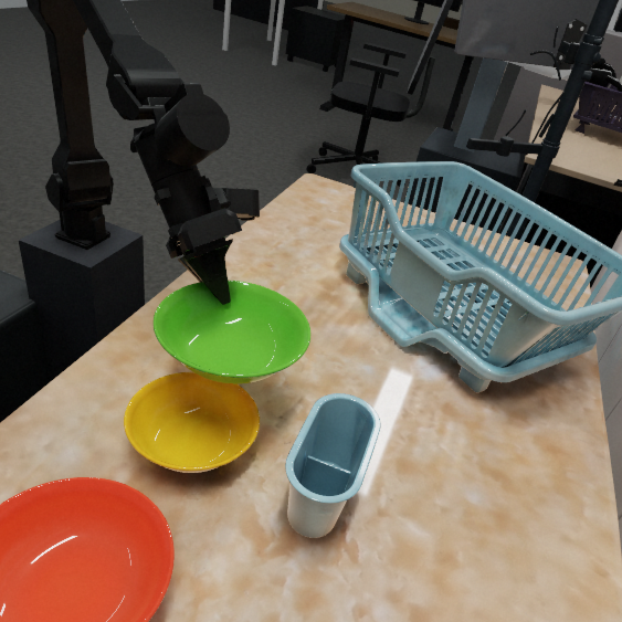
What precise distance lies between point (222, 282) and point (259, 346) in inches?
3.47

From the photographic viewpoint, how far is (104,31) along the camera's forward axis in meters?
0.628

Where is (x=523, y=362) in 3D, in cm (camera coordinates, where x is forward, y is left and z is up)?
(75.2, -30.2, -7.4)

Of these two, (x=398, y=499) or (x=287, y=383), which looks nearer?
(x=398, y=499)

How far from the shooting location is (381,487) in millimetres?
614

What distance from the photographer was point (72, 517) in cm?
49.4

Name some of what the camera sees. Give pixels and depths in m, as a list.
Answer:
- red bowl (71, 536): 0.490 m
- green bowl (280, 328): 0.651 m
- blue dishrack (445, 304): 0.776 m
- yellow bowl (178, 421): 0.632 m
- blue cutlery cup (326, 475): 0.562 m

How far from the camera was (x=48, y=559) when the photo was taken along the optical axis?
1.549ft

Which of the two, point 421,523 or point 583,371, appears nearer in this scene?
point 421,523

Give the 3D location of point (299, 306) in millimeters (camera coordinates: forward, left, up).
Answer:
(888, 18, 6)

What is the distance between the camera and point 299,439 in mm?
529

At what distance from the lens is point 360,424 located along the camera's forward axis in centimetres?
59.0

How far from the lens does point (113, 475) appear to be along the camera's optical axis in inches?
22.35

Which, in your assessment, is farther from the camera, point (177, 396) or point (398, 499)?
point (177, 396)

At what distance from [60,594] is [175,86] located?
1.723 feet

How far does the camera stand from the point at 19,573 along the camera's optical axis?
456 mm

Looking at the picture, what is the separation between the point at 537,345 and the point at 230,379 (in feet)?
1.418

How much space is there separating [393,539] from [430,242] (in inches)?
25.35
